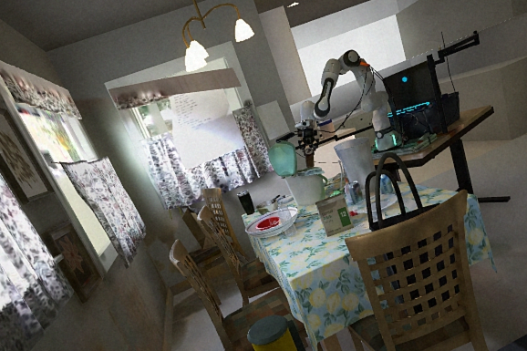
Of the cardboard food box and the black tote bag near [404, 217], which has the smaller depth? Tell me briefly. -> Closer: the black tote bag
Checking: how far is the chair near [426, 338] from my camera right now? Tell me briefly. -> Roughly 129 cm.
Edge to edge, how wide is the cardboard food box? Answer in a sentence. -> It's about 13 cm across.
